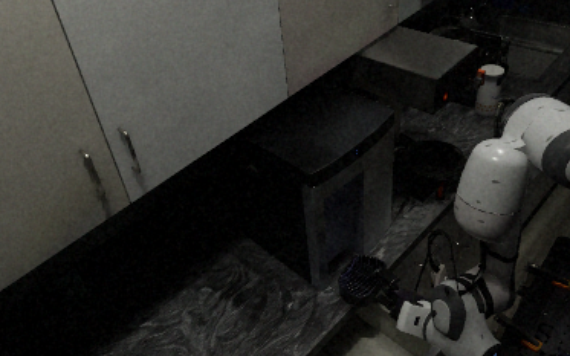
Question: If you measured straight from the spot at pixel <359, 295> to the spot at pixel <561, 317> with a ruler, what would you get? Reply in plain English.
Answer: I get 1.6 ft.

Question: If you stretched a string from the spot at pixel <395, 19> straight to the spot at pixel <294, 242>, how long would it be? Reply in plain English.
Answer: About 2.4 ft apart.

Question: What is the Euclidean distance between the spot at pixel <248, 246> and the spot at pixel <74, 294>? Reply in plain English.
Answer: Somewhere around 1.7 ft.

Question: Depth estimate for the spot at pixel <395, 19>, please. Reply in plain English.
Answer: Estimated at 4.8 ft.

Question: What's the distance to the spot at pixel <74, 294> from the camera position? Reply in plain English.
Answer: The spot at pixel <74, 294> sits about 4.4 ft away.

Question: Does the spot at pixel <483, 37> lie beyond 4 ft of the camera?
Answer: yes

